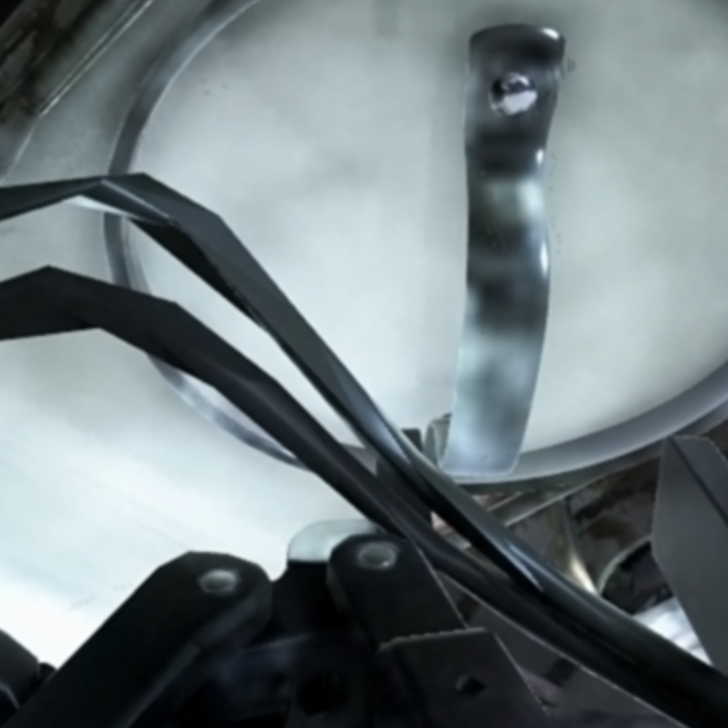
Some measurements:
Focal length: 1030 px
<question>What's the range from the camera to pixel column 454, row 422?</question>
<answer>20.3 cm.</answer>
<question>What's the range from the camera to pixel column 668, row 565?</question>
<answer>16.3 cm.</answer>
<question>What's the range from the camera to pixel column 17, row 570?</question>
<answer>32.7 cm.</answer>
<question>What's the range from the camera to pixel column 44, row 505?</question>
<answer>30.8 cm.</answer>
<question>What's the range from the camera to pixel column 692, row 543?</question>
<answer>15.2 cm.</answer>
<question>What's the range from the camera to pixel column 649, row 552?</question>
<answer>35.8 cm.</answer>
